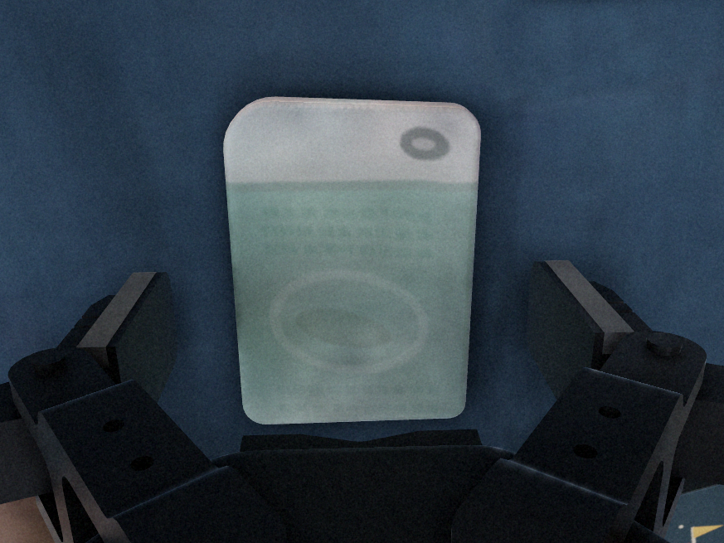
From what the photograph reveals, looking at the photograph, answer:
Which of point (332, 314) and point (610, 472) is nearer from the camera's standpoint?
point (610, 472)

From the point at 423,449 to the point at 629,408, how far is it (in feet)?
0.082

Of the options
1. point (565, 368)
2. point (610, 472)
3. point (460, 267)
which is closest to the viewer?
point (610, 472)

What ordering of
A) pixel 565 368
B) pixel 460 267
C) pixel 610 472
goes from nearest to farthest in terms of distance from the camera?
pixel 610 472, pixel 565 368, pixel 460 267

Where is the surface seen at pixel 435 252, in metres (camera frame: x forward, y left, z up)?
(0.152, -0.016, 0.004)

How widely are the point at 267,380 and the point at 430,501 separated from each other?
9.2 centimetres

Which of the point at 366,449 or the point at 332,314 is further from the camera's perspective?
the point at 332,314

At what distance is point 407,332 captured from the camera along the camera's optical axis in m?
0.159

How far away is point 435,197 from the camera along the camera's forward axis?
147 mm

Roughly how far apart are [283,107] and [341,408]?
7.4cm

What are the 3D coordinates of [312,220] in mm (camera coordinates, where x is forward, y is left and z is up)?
(148, 11, 11)

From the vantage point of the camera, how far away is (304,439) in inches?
3.49

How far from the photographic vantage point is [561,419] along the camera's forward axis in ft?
0.263

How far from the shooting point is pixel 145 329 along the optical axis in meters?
0.128

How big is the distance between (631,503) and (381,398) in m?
0.100

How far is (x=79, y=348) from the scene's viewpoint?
108 millimetres

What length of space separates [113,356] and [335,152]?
0.062 metres

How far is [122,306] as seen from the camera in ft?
0.413

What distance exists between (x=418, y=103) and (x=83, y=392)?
88 mm

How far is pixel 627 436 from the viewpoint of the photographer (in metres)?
0.077

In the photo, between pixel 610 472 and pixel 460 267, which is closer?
pixel 610 472

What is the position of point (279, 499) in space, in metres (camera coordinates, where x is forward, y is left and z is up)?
(0.077, 0.009, -0.026)

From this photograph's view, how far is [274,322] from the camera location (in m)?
0.158
